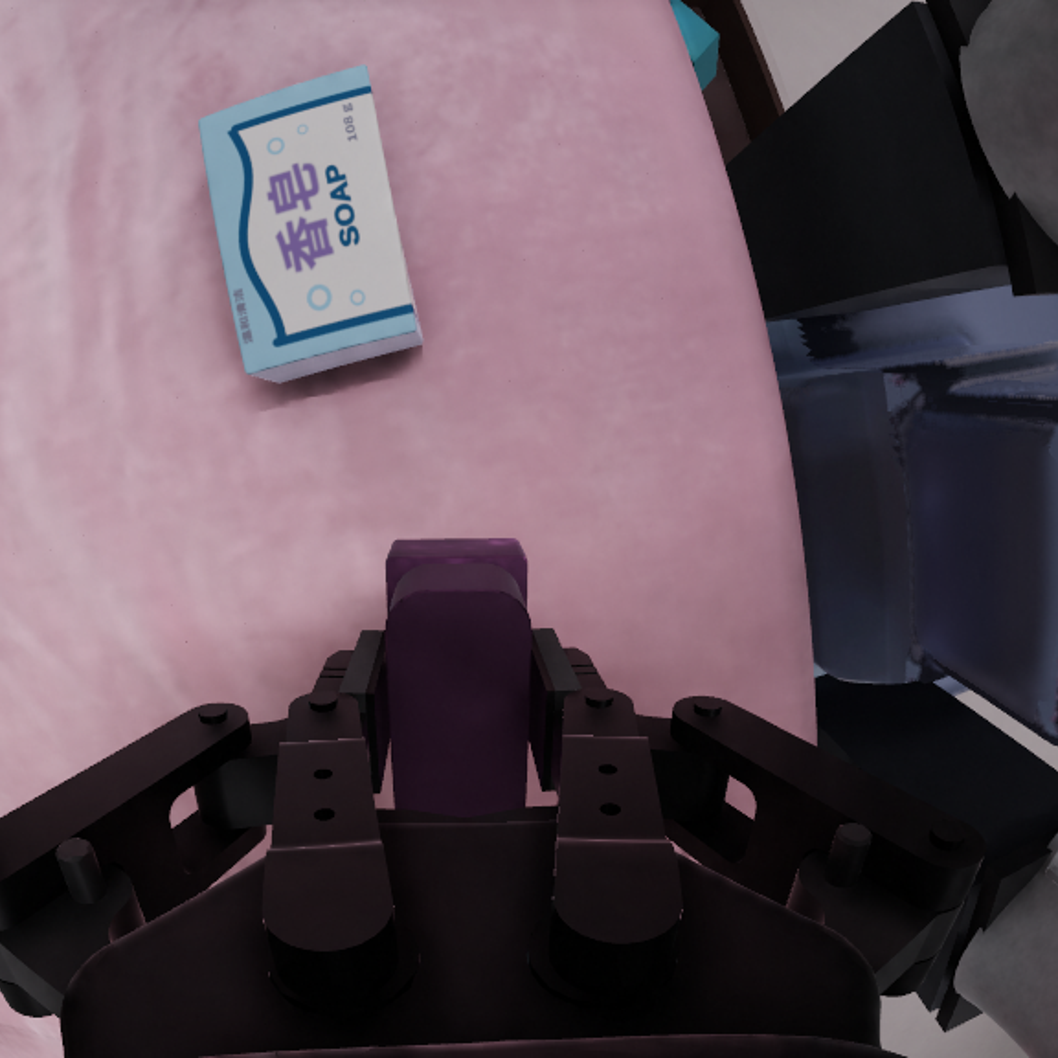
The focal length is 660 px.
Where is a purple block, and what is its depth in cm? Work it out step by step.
Pixel: (438, 651)
Opposite edges: (387, 677), (530, 677)
Size in the image = 530 - 387 = 143 px
Actual size ≈ 2.8 cm
Depth = focal length · actual size / size in the image = 660 · 2.8 / 143 = 12.9 cm
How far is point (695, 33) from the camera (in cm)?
53.8
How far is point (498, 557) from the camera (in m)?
0.144
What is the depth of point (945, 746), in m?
0.429
